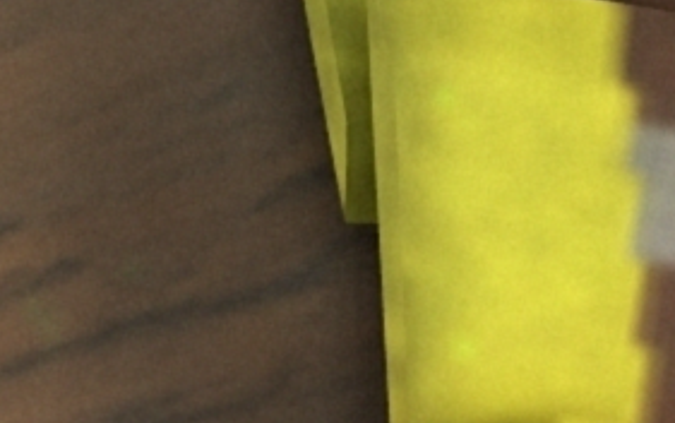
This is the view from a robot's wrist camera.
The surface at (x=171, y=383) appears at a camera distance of 12.2 cm.
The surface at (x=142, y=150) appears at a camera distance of 12.0 cm.
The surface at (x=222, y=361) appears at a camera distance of 12.1 cm.
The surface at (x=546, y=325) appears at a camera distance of 9.2 cm.
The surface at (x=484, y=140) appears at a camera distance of 9.2 cm.
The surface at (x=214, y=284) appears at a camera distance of 12.0 cm.
